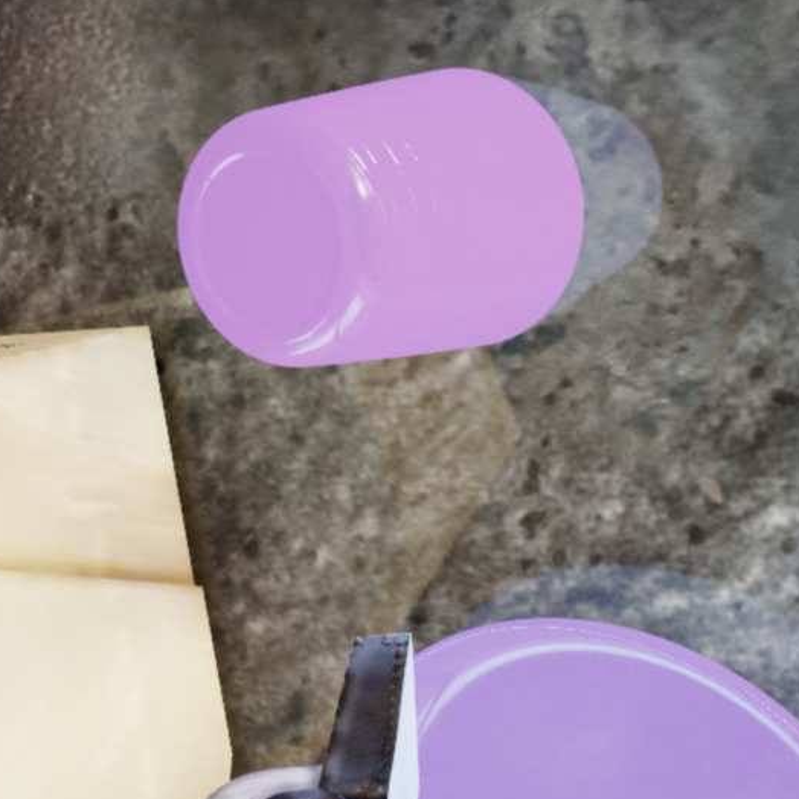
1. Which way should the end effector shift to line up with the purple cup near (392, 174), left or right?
left
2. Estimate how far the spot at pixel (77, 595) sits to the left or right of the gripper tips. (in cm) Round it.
15 left
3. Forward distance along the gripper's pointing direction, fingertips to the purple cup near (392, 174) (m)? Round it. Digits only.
0.12
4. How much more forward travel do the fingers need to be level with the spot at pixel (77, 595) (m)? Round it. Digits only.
0.19
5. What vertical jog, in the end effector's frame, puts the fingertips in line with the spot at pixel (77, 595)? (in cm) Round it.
8 down
